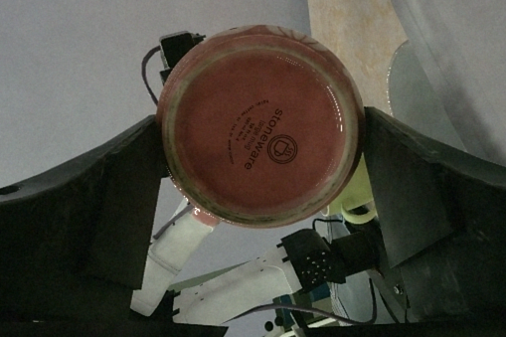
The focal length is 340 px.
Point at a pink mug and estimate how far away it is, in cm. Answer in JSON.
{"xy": [259, 94], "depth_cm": 13.5}
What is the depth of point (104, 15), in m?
0.647
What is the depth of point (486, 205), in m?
0.071
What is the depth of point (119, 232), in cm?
10.6
